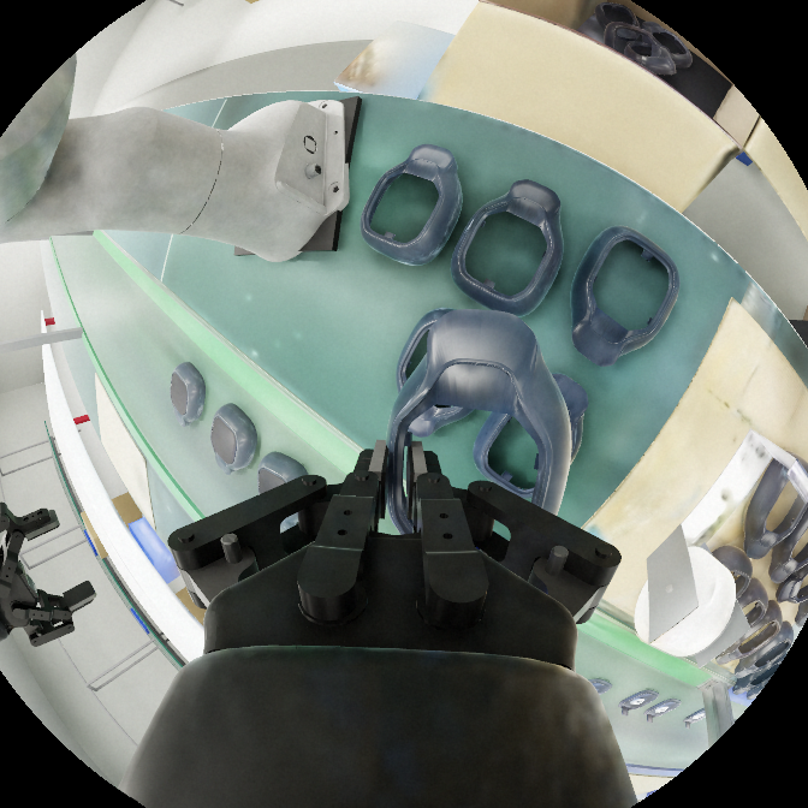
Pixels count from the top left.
How far is it from the fingertips to the grey rectangular plate @ <663, 589>? -> 28.8 cm
